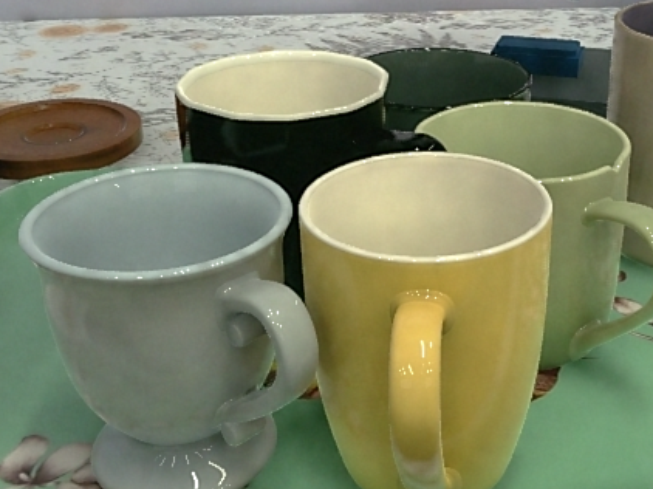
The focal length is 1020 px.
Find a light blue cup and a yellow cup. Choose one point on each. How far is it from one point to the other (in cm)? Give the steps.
Light blue cup: at (175, 369), depth ≈ 31.6 cm
Yellow cup: at (393, 382), depth ≈ 26.8 cm
Offset across the image ≈ 6.9 cm
Depth offset = 31.6 - 26.8 = 4.8 cm
Distance = √(offset across the image² + depth offset²) = √(6.9² + 4.8²) = 8.4 cm
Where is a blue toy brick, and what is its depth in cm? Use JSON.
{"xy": [542, 51], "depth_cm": 73.2}
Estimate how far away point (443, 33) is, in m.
0.890
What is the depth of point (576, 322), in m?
0.405
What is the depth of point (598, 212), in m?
0.379
